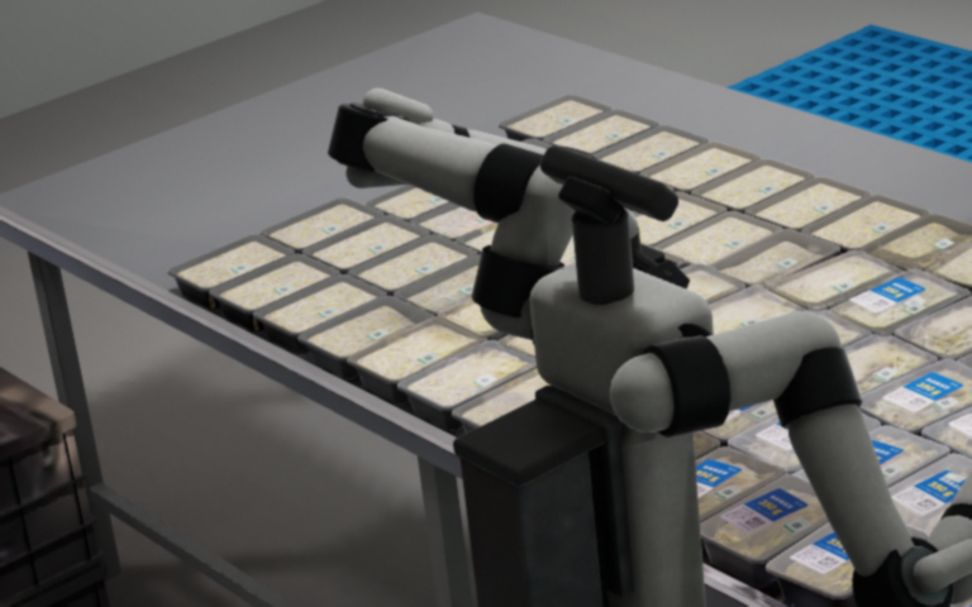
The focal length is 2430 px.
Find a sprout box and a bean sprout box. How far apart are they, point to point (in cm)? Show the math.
Sprout box: at (878, 312), depth ≈ 353.1 cm
Bean sprout box: at (337, 337), depth ≈ 365.5 cm
Difference in the image plane ≈ 79.6 cm
Depth difference = 365.5 - 353.1 = 12.4 cm
Total distance = √(difference in the image plane² + depth difference²) = √(79.6² + 12.4²) = 80.6 cm
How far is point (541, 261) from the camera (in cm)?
266.7
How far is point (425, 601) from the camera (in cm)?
453.0
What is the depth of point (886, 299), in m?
3.563
